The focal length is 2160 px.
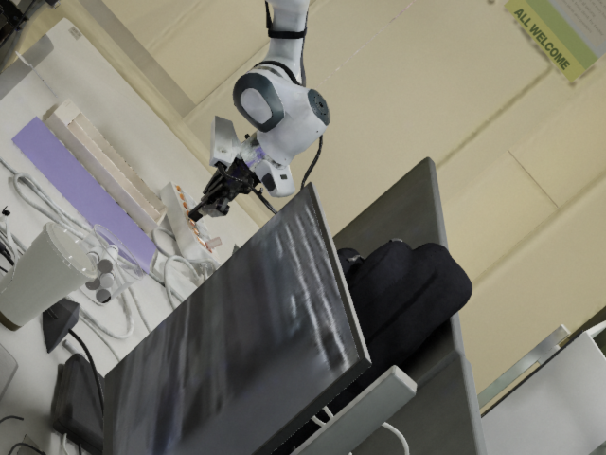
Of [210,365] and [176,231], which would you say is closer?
[210,365]

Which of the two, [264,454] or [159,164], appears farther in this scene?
[159,164]

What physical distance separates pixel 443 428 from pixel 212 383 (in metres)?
0.572

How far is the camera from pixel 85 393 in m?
2.917

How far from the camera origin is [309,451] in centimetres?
251.5

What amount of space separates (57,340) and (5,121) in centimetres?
78.0

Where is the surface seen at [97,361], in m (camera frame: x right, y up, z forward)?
(-0.301, -0.196, 3.166)

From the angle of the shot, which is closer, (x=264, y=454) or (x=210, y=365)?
(x=264, y=454)

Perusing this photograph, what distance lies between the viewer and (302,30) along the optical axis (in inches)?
157.45

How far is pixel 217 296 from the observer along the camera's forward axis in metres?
2.739

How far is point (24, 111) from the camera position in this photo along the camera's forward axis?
12.668 ft

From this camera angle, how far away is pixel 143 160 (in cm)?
436.8

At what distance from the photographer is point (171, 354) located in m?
2.697

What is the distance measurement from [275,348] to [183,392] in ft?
0.565

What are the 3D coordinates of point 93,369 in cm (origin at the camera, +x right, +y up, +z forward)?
(-28.7, -19.4, 296.4)

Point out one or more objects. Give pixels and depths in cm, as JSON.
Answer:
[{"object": "computer monitor", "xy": [284, 326], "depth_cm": 247.1}, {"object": "cream divided box", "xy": [142, 210], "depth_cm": 394.2}, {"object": "power strip cord", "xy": [176, 259], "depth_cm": 385.6}]

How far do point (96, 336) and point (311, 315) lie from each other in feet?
2.889

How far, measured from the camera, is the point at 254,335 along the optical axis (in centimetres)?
252.6
